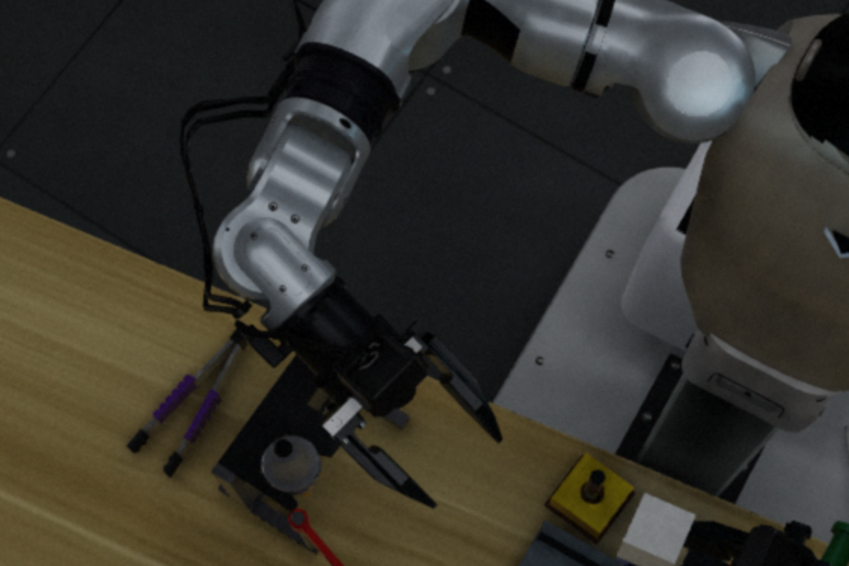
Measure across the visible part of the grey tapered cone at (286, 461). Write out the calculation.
Actual span ≈ 4.6 cm
Endpoints: (265, 451), (319, 478)
Span in pixels = √((319 - 265)² + (478 - 451)²) = 60 px
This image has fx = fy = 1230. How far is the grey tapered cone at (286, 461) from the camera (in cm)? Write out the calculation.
Distance from the camera = focal length · actual span / span in pixels = 1230 · 4.6 / 60 = 94.3 cm
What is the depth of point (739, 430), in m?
1.271
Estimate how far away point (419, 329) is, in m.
0.762
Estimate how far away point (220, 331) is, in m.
1.075
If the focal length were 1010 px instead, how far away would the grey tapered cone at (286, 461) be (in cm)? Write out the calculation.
Distance from the camera = focal length · actual span / span in pixels = 1010 · 4.6 / 60 = 77.4 cm
